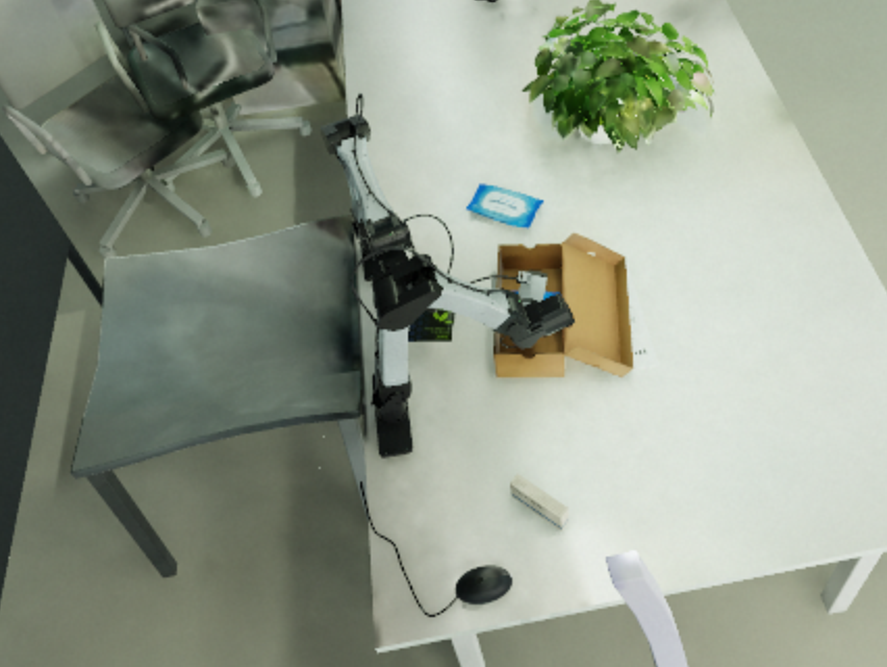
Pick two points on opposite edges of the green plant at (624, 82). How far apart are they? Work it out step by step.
True span ≈ 34.3 cm
Endpoints: (602, 143), (649, 14)
Span in pixels = √((649 − 602)² + (143 − 14)²) = 137 px
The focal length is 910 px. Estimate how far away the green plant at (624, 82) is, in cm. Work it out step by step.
Distance = focal length × true span ÷ span in pixels = 910 × 34.3 ÷ 137 = 227.8 cm
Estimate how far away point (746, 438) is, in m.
1.815
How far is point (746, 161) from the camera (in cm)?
231.0
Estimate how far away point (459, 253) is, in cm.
220.2
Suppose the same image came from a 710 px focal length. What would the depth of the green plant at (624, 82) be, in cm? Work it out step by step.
Distance = focal length × true span ÷ span in pixels = 710 × 34.3 ÷ 137 = 177.8 cm
